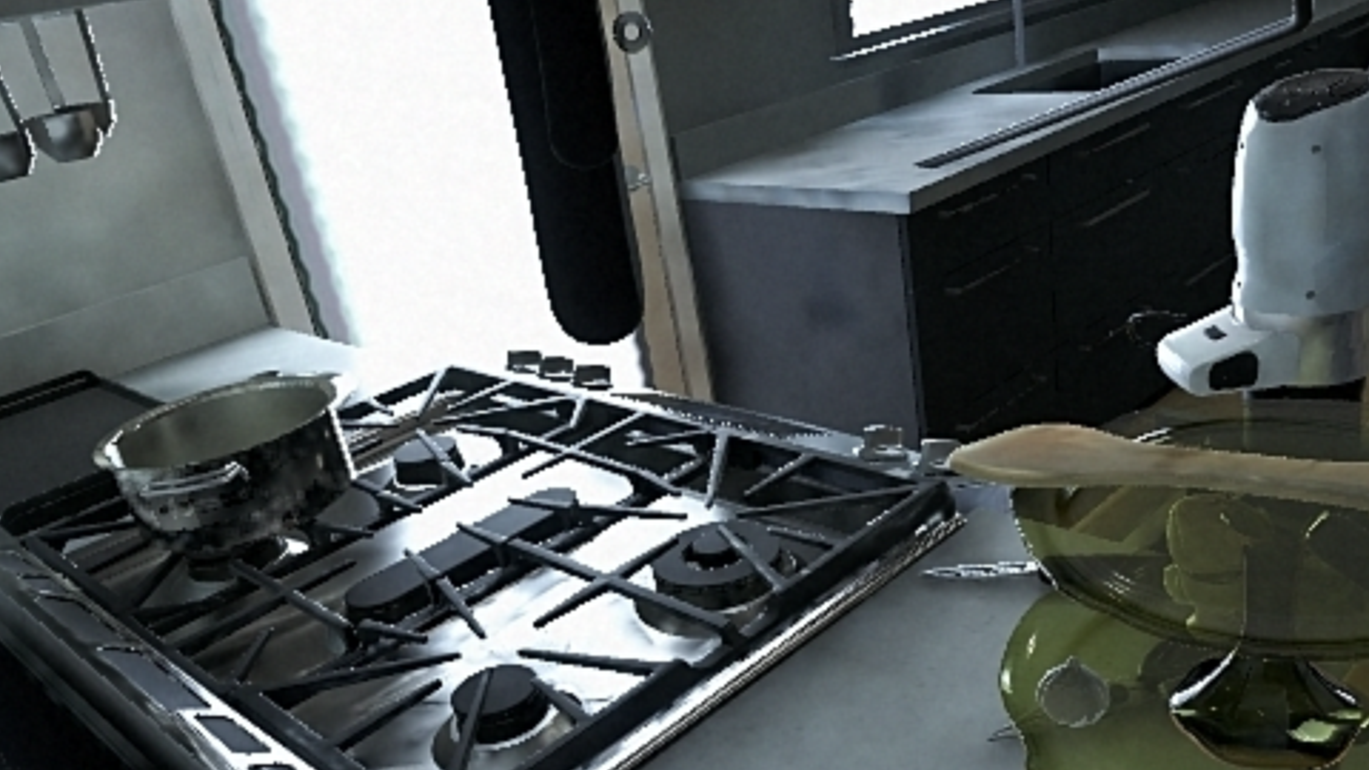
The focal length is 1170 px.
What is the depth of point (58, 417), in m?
1.629
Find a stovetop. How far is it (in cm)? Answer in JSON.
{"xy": [645, 697], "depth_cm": 78.6}
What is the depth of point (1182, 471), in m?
0.540
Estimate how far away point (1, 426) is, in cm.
163.1
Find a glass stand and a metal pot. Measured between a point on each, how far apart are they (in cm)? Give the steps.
Glass stand: at (1287, 588), depth ≈ 46.8 cm
Metal pot: at (255, 457), depth ≈ 105.3 cm
Difference across the image ≈ 67.9 cm
Depth difference = 105.3 − 46.8 = 58.5 cm
Distance = √(difference across the image² + depth difference²) = √(67.9² + 58.5²) = 89.6 cm
